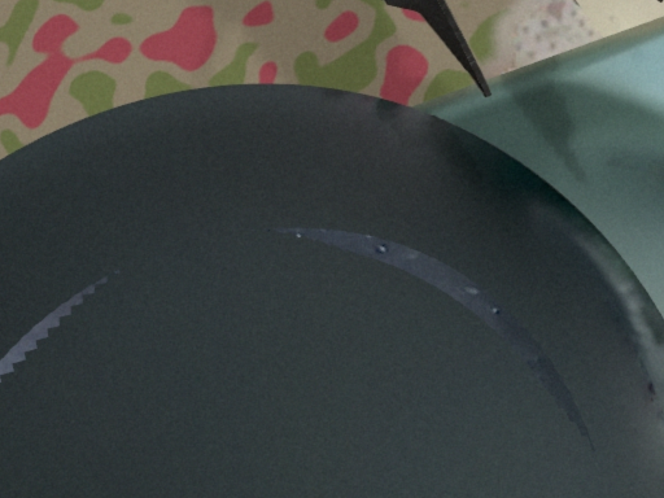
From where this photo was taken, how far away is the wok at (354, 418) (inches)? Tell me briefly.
The depth of the wok at (354, 418) is 17 in.
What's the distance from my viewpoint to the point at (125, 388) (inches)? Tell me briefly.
In camera coordinates, the point at (125, 388) has a depth of 18 in.
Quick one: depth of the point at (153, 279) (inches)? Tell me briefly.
In this image, the depth of the point at (153, 279) is roughly 18 in.
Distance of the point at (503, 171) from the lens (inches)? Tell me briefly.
Looking through the camera, the point at (503, 171) is about 14 in away.
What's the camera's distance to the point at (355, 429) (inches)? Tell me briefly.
The point at (355, 429) appears at a camera distance of 16 in.
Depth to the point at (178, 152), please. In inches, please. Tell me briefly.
The camera sees the point at (178, 152) at a depth of 16 in.
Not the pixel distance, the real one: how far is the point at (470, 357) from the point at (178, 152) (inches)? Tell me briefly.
Measured point to point, the point at (470, 357) and the point at (178, 152) are 5 in apart.
